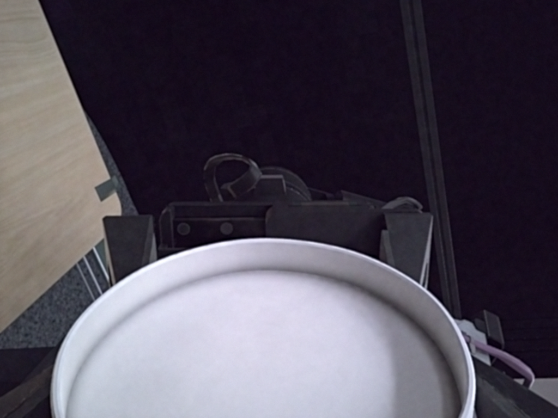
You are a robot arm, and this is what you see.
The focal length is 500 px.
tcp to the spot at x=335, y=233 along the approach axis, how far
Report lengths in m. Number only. 0.121
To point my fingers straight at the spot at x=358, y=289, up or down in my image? up
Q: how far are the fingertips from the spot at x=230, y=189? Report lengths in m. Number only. 0.166
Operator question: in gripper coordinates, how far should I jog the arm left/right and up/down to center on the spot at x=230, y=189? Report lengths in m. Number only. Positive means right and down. (-0.018, +0.030)
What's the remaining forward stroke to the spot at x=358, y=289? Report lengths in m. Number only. 0.009
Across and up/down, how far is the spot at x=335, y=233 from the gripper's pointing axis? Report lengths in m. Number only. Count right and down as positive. (+0.030, +0.034)
